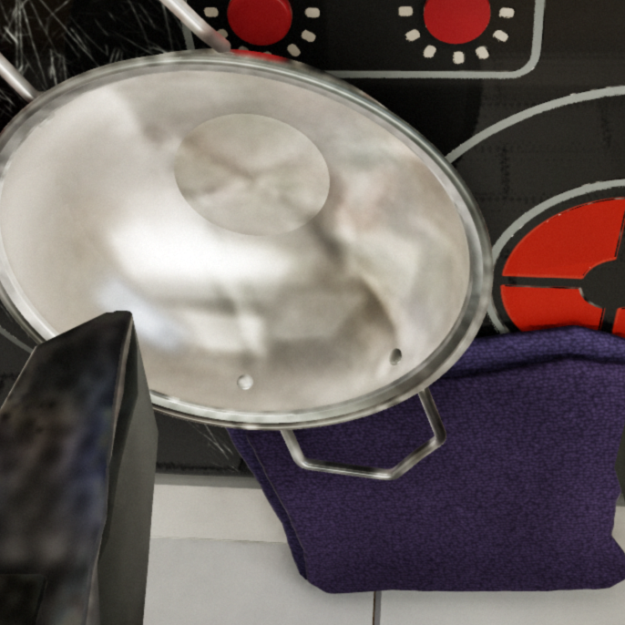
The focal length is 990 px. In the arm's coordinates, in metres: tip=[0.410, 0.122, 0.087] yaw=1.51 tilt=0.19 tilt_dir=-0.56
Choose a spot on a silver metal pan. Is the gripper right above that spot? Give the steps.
Silver metal pan: at (289, 237)
Spot straight below the gripper: (405, 15)
Gap right in the picture ≈ -0.023 m
Gap up in the picture ≈ -0.055 m
Picture right, in the arm's axes = (cos(yaw), sin(yaw)) = (cos(1.51), sin(1.51)) = (0.061, 0.998)
Picture up, in the arm's axes = (-sin(yaw), cos(yaw)) = (-0.998, 0.061)
Move = gap right × picture right + gap up × picture up = -0.023 × (0.061, 0.998) + (-0.055) × (-0.998, 0.061) = (0.053, -0.026) m
Goal = tip + move = (0.410, 0.122) + (0.053, -0.026) = (0.463, 0.096) m
Length of the move = √(0.053² + (-0.026)²) = 0.059 m
Lined up (within 0.02 m)? 0.059 ≥ 0.02, so no
